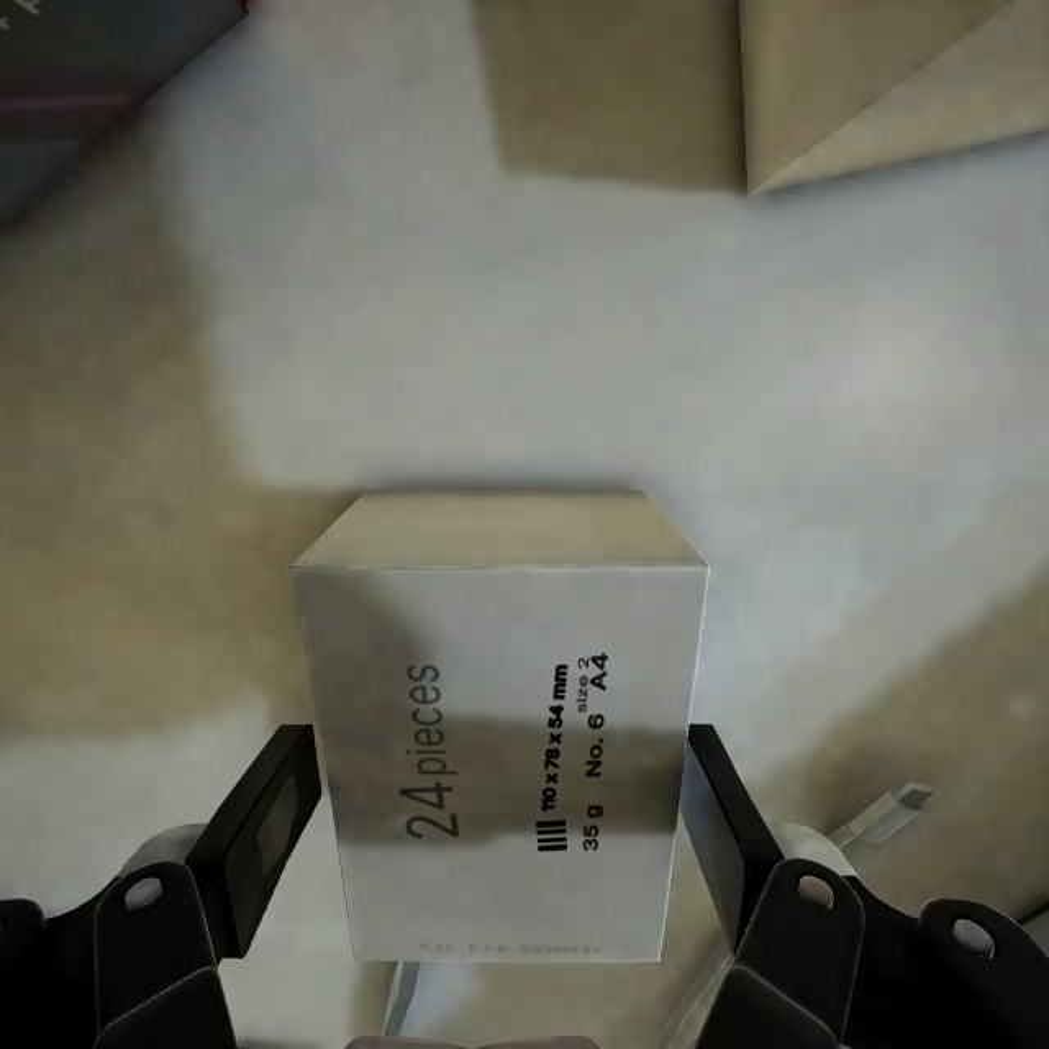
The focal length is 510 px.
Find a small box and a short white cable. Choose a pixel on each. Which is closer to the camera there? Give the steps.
Small box: at (474, 741), depth ≈ 10.5 cm
Short white cable: at (872, 825), depth ≈ 16.4 cm
Depths: 10.5 < 16.4
Answer: small box
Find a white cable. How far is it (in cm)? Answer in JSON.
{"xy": [722, 959], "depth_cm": 19.6}
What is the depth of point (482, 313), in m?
0.132
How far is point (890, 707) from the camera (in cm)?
17.0
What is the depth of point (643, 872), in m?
0.118
